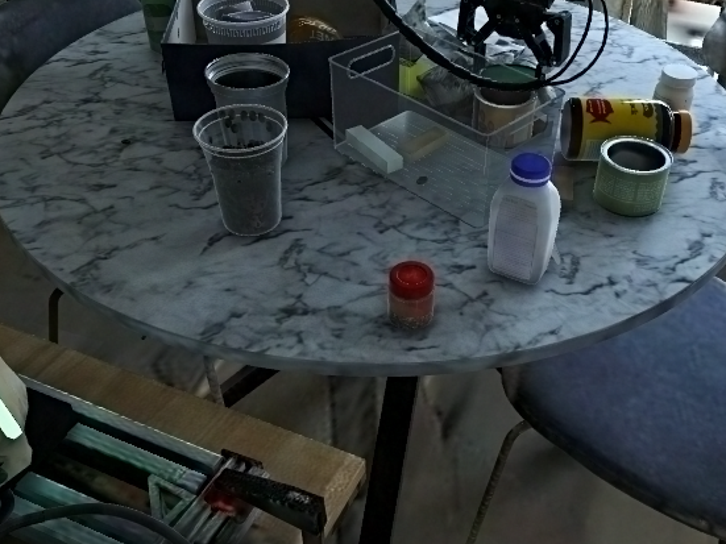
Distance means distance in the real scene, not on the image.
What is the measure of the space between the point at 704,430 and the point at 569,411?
0.665 feet

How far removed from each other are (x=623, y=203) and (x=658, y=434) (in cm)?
35.6

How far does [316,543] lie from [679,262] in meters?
0.51

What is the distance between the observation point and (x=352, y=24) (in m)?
1.31

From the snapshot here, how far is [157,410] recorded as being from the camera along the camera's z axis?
75.7 centimetres

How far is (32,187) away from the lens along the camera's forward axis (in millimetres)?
990

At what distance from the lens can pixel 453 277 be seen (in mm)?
849

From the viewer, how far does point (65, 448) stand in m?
0.71

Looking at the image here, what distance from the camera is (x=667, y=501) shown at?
966mm

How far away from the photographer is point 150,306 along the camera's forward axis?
0.82 metres

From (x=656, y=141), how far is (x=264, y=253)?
1.652 feet

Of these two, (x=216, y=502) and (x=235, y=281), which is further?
(x=235, y=281)

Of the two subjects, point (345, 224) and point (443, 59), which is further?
point (345, 224)

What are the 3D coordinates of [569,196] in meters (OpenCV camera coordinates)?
(0.248, -0.090, 0.935)

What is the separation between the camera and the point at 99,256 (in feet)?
2.91

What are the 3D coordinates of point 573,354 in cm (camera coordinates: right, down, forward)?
(31.9, 12.5, 117.9)

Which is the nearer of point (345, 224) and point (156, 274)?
point (156, 274)
